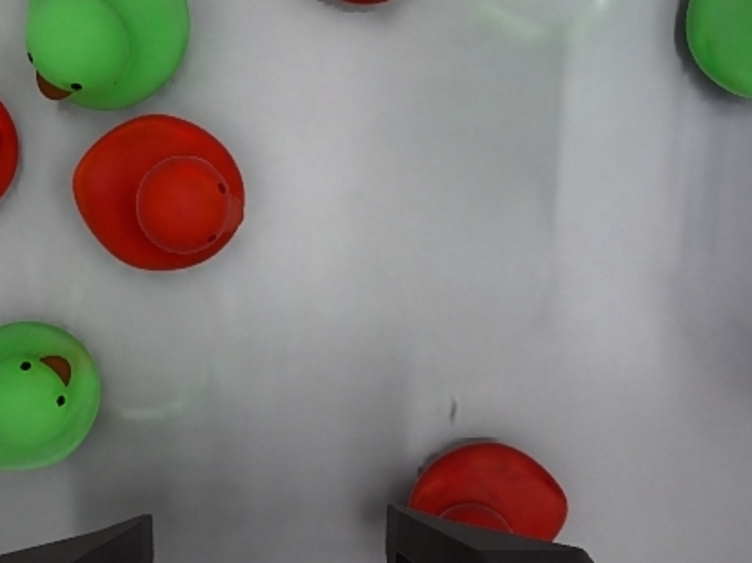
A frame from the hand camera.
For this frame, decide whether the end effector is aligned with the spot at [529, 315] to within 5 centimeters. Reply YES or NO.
NO.
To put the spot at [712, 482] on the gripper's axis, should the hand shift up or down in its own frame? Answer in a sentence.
In the end effector's frame, the vertical direction toward the spot at [712, 482] is down.
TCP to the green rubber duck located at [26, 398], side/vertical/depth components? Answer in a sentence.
The gripper-frame move from the fingertips to the green rubber duck located at [26, 398] is 7.0 centimeters to the left, 2.8 centimeters up and 2.5 centimeters forward.
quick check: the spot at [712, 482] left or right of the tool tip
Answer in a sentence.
With respect to the fingers, the spot at [712, 482] is located on the right.
